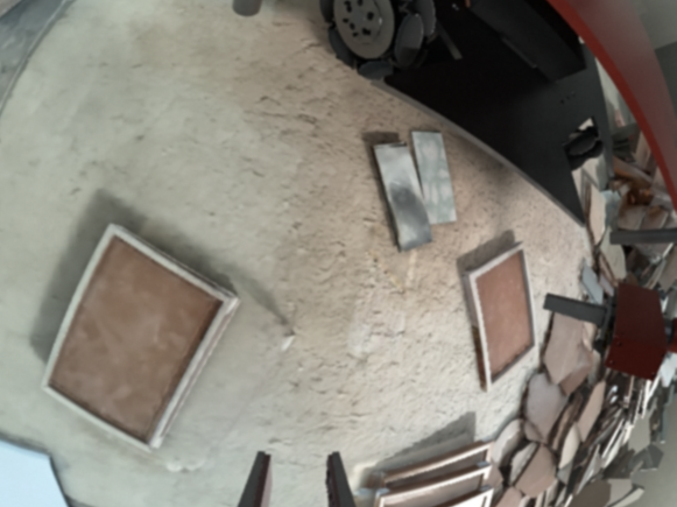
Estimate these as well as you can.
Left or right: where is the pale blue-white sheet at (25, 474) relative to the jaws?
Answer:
left
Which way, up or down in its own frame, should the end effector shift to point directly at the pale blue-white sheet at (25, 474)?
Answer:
down
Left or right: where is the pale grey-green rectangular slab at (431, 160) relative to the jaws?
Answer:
right
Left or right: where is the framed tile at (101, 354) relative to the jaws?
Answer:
left
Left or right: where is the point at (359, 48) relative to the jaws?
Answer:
right
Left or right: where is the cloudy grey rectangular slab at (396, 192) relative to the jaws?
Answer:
right
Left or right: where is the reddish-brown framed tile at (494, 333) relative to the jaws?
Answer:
right
